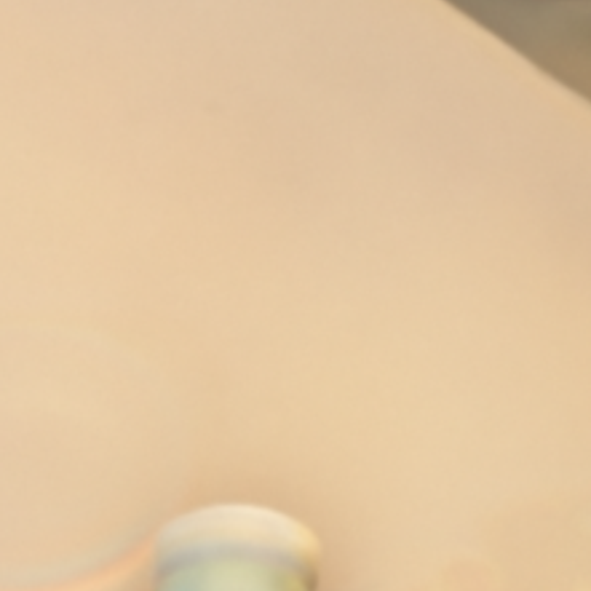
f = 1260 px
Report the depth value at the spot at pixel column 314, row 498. 0.151m
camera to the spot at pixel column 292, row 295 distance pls 0.173m
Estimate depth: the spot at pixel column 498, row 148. 0.189m
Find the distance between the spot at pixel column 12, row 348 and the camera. 0.166m
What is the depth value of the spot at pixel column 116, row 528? 0.148m
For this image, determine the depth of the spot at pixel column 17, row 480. 0.153m
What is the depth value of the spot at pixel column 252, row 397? 0.161m
